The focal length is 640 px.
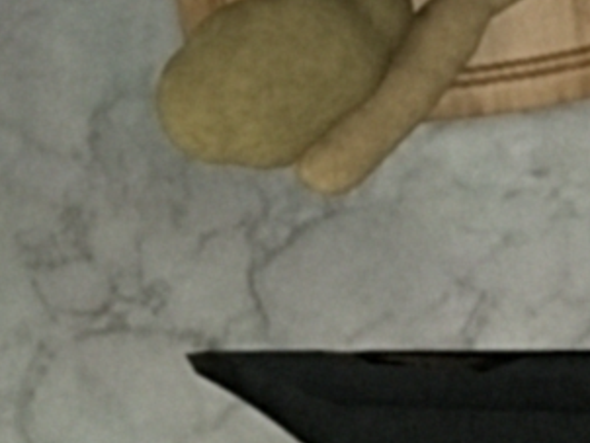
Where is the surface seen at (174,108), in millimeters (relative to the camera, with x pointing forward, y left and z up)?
(134, 25, 24)

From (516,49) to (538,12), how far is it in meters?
0.018

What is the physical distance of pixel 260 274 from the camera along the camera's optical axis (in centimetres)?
31.3

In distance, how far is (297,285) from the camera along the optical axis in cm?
31.3

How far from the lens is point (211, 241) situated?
312 mm

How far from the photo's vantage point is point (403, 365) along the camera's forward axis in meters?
0.018

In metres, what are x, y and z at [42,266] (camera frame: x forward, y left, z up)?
(0.323, 0.121, -0.020)

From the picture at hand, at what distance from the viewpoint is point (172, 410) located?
33.3cm

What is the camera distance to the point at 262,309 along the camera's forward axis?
31.7 centimetres

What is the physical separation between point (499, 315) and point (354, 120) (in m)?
0.201

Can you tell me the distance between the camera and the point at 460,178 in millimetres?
294

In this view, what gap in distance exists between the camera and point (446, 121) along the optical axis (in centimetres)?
28.9

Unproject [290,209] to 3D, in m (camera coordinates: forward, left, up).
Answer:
(0.305, 0.002, 0.006)

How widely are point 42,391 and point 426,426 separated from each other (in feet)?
1.153

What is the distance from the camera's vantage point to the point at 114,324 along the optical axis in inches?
12.83
